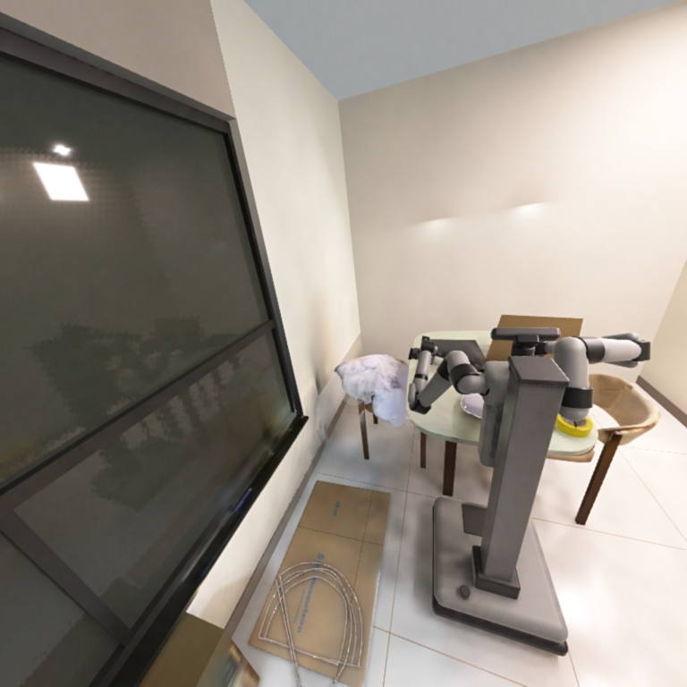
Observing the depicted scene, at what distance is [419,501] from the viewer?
165.5 centimetres

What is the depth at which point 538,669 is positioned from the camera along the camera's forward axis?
1.011 m

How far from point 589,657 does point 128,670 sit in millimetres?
1637

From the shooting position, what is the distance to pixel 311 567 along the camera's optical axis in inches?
54.90

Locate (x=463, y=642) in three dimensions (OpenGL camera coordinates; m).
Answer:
(0.499, -1.242, -1.096)

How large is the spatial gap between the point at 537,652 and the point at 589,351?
1233 mm

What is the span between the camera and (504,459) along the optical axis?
81.7cm

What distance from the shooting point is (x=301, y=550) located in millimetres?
1474

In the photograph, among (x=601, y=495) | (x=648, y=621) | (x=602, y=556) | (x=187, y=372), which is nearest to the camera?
(x=187, y=372)

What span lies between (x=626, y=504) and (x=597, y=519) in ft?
0.736

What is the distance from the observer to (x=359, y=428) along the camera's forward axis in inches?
90.70

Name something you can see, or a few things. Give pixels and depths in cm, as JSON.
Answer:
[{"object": "light brown chair", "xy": [624, 411], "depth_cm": 136.2}, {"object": "flat cardboard", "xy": [346, 521], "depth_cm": 158.6}]

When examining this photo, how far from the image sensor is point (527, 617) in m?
1.011

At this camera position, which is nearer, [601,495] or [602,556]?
[602,556]

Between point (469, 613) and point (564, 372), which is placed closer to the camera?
point (564, 372)

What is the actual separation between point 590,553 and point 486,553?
0.766 metres

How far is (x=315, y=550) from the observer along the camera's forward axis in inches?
57.70

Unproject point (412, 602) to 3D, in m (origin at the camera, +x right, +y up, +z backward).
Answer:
(0.322, -1.205, -1.228)
